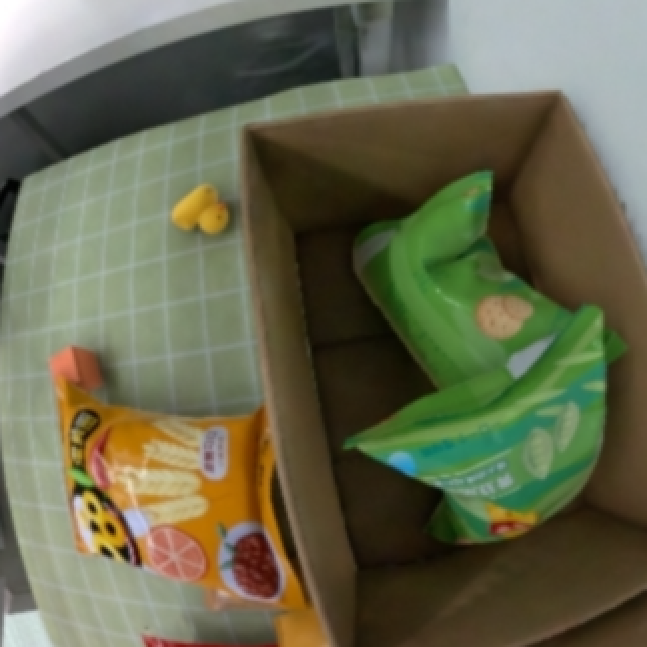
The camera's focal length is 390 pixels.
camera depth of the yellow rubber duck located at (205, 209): 332 millimetres
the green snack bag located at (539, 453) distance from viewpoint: 161 millimetres
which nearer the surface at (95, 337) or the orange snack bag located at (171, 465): the orange snack bag located at (171, 465)
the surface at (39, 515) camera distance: 326 millimetres
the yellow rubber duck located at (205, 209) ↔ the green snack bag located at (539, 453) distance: 314 millimetres
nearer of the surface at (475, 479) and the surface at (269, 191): the surface at (475, 479)
